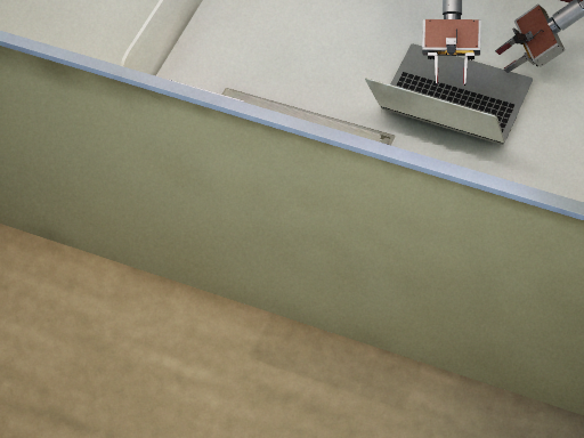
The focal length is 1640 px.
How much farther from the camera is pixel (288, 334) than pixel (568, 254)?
0.87 m.
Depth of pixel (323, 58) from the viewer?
4.65 m.
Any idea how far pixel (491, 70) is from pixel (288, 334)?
1.06 m.
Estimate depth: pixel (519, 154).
4.42 m.
